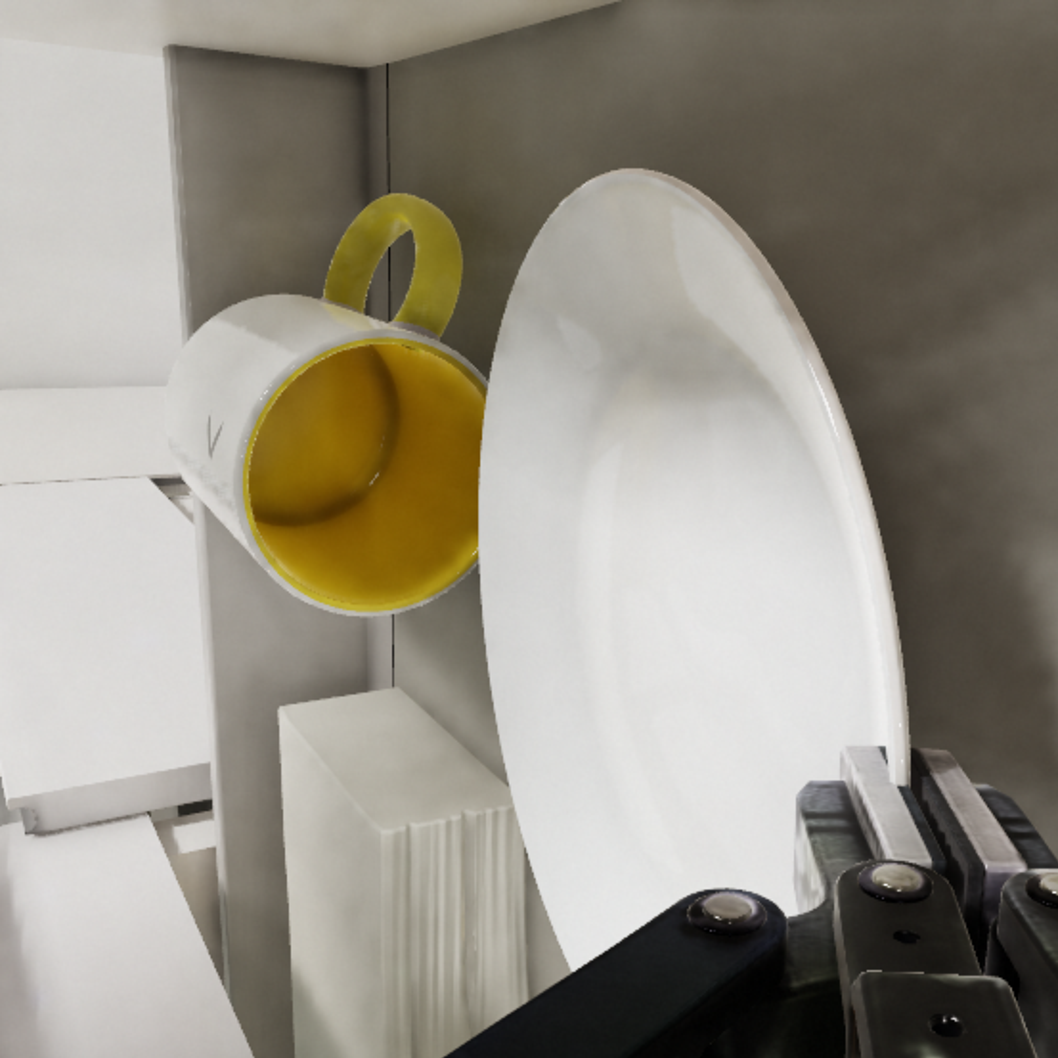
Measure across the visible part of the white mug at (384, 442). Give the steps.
Real size ~ 10.8 cm
Opposite edges: (277, 294), (474, 567)
Apparent size = sqrt((474 - 277)**2 + (567 - 294)**2) = 337 px
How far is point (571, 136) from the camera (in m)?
0.287
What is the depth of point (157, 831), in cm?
48.4
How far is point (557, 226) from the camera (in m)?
0.233
